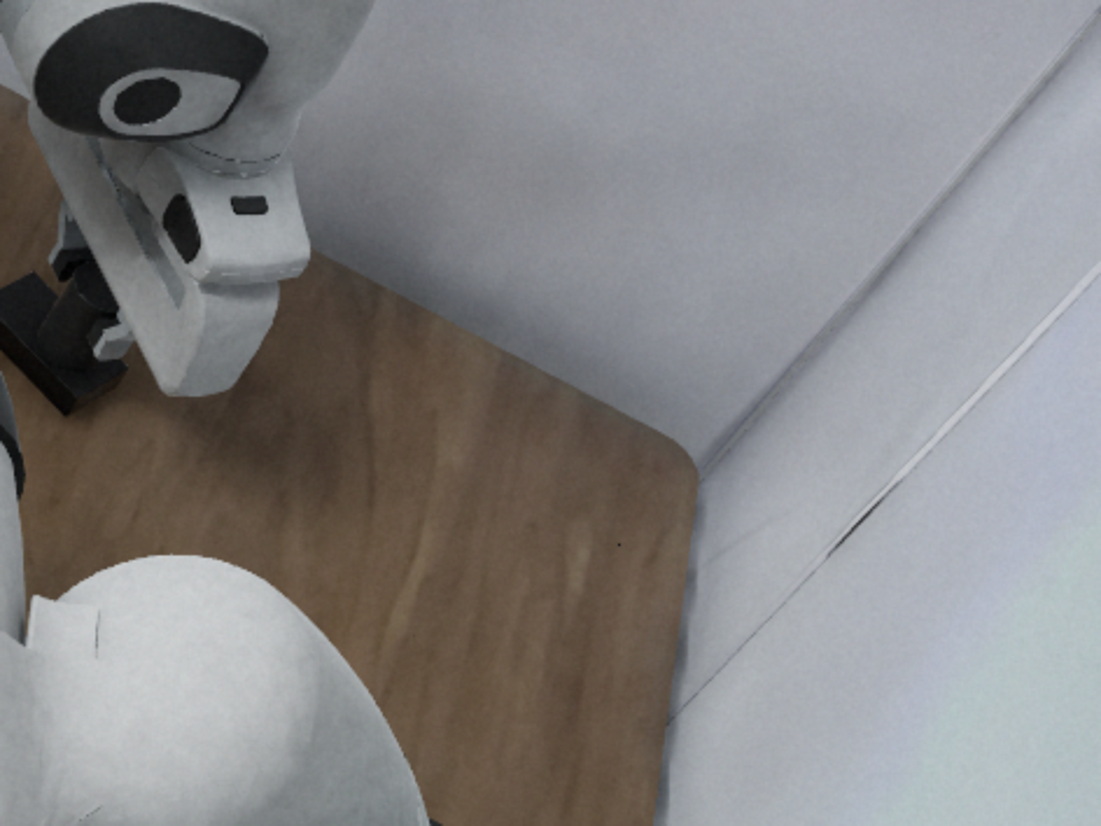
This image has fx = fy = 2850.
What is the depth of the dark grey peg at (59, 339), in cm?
161.4
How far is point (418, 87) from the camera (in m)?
1.646
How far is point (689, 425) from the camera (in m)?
1.762
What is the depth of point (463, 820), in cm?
147.2
